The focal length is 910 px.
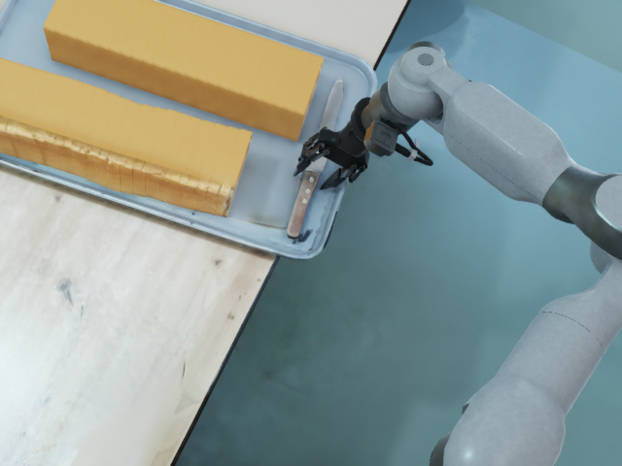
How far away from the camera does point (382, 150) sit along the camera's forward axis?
1297 mm

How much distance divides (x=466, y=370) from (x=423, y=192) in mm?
509

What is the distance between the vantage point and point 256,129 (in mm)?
1553

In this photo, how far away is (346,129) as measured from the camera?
4.535 ft

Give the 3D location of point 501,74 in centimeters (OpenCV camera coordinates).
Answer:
(57.0, -47.4, 272.1)

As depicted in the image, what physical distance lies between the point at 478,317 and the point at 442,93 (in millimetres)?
1320

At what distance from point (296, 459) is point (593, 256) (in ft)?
4.23

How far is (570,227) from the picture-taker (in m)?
2.57

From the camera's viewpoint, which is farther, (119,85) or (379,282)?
(379,282)

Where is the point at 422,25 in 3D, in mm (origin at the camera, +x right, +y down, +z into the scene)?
(335, -624, 2743)

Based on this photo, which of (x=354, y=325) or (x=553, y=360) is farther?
(x=354, y=325)

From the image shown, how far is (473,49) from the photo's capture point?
8.982 ft

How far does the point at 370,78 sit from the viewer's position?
5.256 ft

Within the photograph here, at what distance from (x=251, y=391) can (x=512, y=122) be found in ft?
4.31

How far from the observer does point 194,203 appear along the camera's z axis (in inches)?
57.52

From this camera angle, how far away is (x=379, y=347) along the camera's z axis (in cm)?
238.1

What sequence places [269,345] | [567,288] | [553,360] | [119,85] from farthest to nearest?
1. [567,288]
2. [269,345]
3. [119,85]
4. [553,360]
